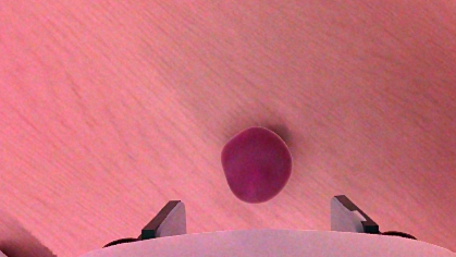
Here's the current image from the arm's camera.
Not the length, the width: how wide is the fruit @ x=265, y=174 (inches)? 1.9 in
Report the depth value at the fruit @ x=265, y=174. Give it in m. 0.178 m
